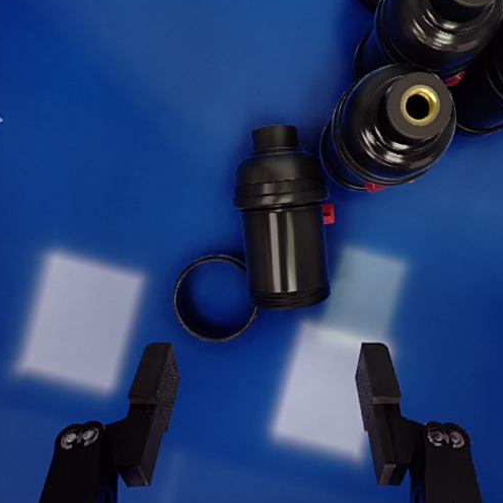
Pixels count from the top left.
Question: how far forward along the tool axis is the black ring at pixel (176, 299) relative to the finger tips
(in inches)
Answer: Roughly 2.1 in ahead of the tips.

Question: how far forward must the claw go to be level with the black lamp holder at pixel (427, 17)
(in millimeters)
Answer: Roughly 63 mm.

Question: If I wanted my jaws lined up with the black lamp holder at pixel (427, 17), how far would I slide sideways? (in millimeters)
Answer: Just about 50 mm right.

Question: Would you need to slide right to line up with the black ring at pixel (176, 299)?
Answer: no

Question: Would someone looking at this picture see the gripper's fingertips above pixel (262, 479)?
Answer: Yes.

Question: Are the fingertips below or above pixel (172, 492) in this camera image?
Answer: In the camera image, the fingertips are above pixel (172, 492).

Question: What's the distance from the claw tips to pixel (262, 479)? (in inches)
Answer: 4.2 in away.

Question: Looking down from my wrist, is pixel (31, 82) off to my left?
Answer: yes

